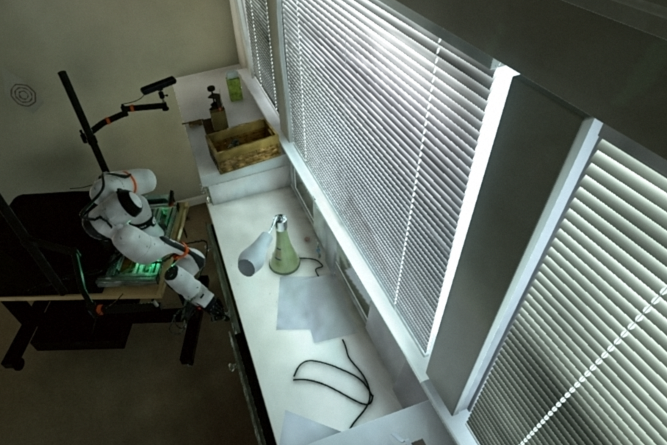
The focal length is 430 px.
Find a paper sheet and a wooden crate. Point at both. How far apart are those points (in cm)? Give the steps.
Paper sheet: at (327, 324), depth ≈ 165.5 cm
Wooden crate: at (266, 146), depth ≈ 204.9 cm
Difference in the image plane ≈ 79.1 cm
Depth difference = 204.9 − 165.5 = 39.4 cm
Total distance = √(difference in the image plane² + depth difference²) = √(79.1² + 39.4²) = 88.4 cm
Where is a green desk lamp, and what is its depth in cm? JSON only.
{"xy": [256, 253], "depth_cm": 148.5}
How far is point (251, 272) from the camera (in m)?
1.50
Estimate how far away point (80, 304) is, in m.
2.54
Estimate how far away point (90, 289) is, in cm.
195.5
